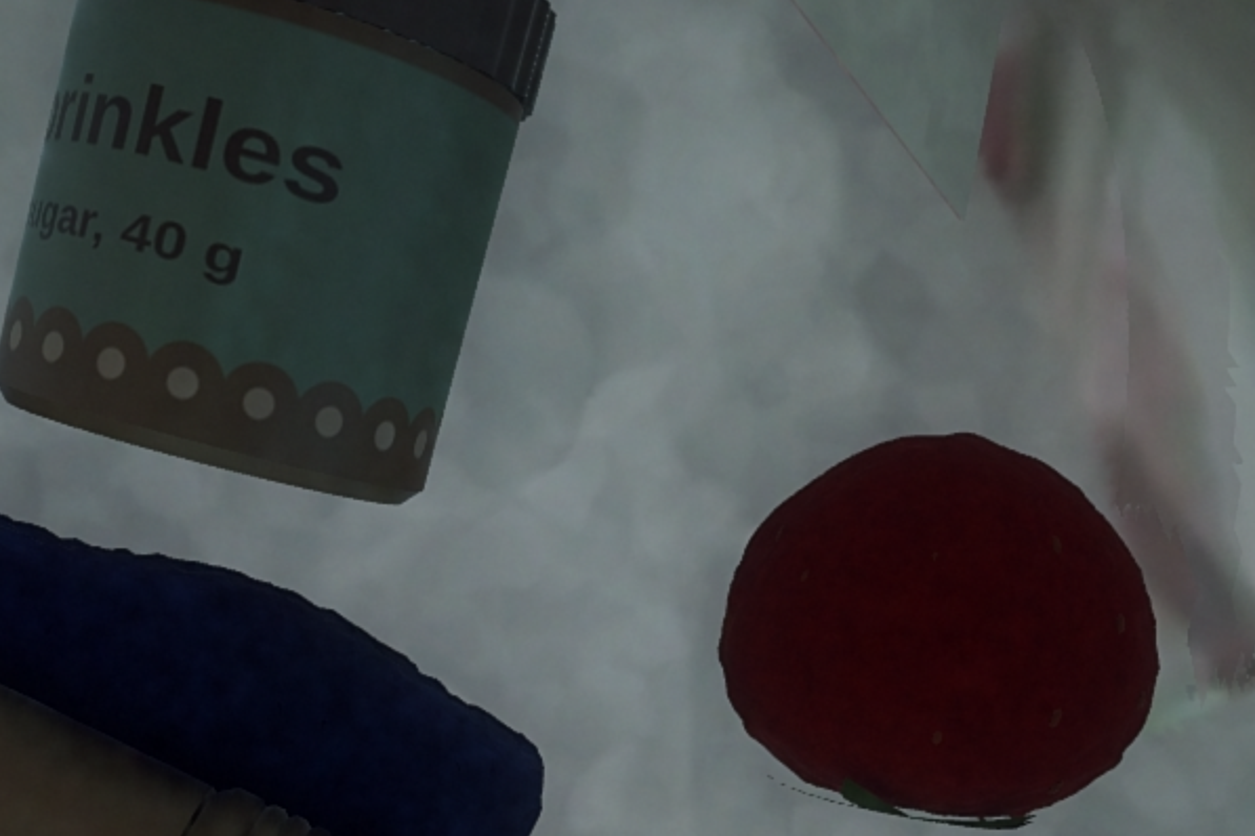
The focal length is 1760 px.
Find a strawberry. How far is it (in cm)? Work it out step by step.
Location: (1022, 664)
Edge pixels: (729, 585), (1159, 667)
Size in the image = √((1159 − 729)² + (667 − 585)²) = 438 px
Real size ≈ 4.4 cm
Distance from the camera = focal length × real size / size in the image = 1760 × 4.4 / 438 = 17.7 cm
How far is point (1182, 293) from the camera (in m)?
0.205
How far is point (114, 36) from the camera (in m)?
0.165
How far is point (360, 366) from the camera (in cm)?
17.0
